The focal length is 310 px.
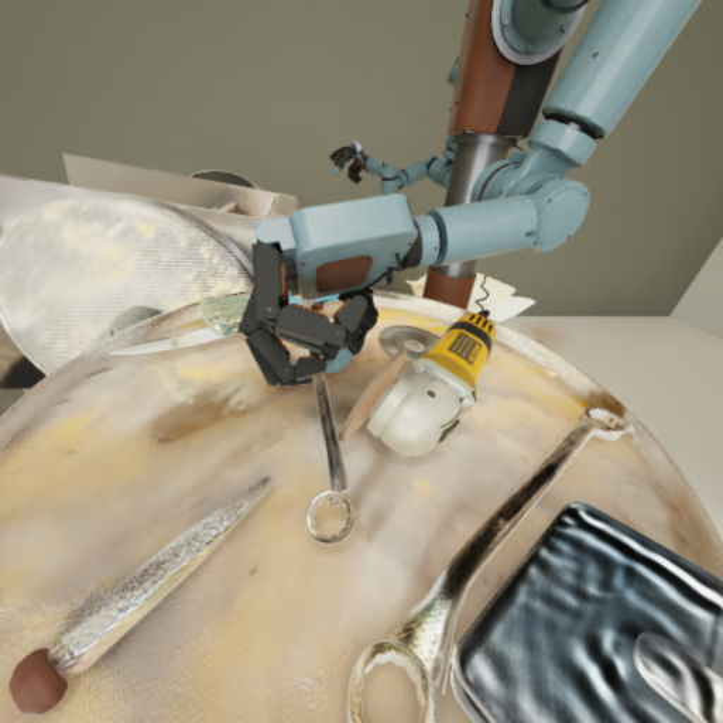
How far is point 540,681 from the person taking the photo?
0.480ft

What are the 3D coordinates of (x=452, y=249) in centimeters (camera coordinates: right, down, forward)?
(7.7, -9.4, 26.3)

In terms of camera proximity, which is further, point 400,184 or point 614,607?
point 400,184

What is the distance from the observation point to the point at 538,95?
0.688m

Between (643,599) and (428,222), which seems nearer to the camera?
(643,599)

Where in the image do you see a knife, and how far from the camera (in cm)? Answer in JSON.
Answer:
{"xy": [147, 346], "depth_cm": 36.7}

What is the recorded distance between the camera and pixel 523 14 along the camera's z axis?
542 millimetres

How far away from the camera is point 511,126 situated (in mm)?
728

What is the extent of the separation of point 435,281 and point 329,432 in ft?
2.743

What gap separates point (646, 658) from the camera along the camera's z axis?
0.151 m

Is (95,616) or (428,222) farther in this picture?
(428,222)

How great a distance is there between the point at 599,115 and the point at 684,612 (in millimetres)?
357

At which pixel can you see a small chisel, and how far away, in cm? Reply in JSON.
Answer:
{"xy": [82, 646], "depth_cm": 14.9}

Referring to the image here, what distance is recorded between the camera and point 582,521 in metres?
0.222

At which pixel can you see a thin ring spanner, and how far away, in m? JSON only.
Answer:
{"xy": [328, 421], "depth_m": 0.259}

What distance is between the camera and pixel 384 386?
26.2cm

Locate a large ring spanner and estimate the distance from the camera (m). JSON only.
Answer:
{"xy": [425, 648], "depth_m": 0.162}

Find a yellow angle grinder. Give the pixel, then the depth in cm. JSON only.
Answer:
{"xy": [446, 403], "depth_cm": 26.4}

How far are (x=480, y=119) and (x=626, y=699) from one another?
936mm

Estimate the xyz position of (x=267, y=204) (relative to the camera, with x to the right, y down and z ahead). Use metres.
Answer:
(-0.347, -0.582, 1.155)

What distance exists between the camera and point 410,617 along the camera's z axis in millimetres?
172
